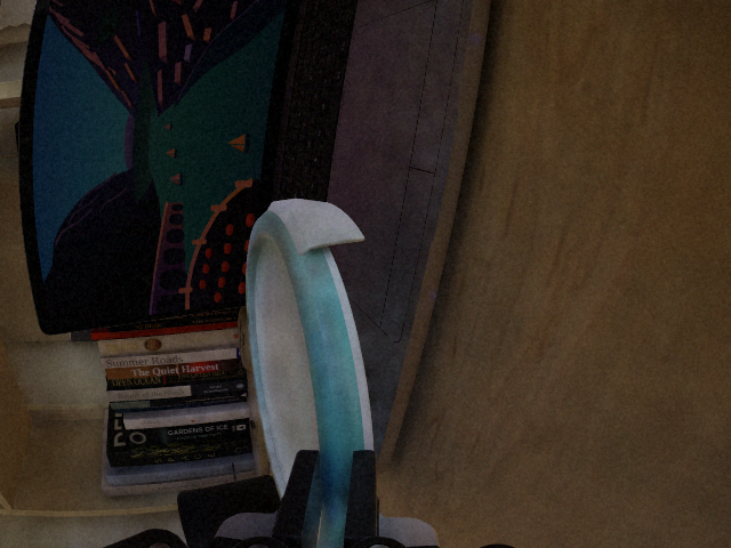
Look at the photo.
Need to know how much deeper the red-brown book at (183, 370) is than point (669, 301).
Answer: 37.8 centimeters
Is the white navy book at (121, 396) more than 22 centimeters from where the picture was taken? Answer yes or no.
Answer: yes
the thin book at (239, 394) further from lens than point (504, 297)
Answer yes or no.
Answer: yes
